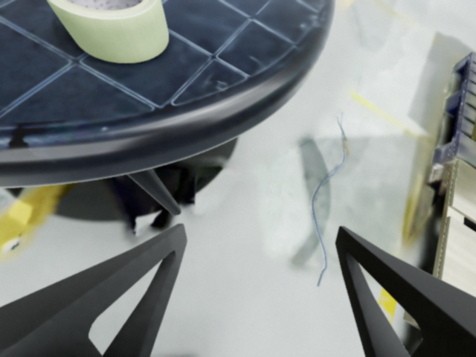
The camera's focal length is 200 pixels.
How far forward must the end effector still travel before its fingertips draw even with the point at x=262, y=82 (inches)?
About 7.9 in along the axis.
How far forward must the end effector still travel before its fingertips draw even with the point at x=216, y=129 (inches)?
About 6.1 in along the axis.
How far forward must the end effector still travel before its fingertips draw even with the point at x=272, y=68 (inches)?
About 8.7 in along the axis.
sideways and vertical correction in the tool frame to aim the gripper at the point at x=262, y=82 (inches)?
Move the gripper 0.1 in left and 3.0 in up.
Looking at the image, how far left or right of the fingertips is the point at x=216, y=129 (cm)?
It's 5.9 cm left.
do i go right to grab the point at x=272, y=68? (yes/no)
yes
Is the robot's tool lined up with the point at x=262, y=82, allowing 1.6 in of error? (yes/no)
no
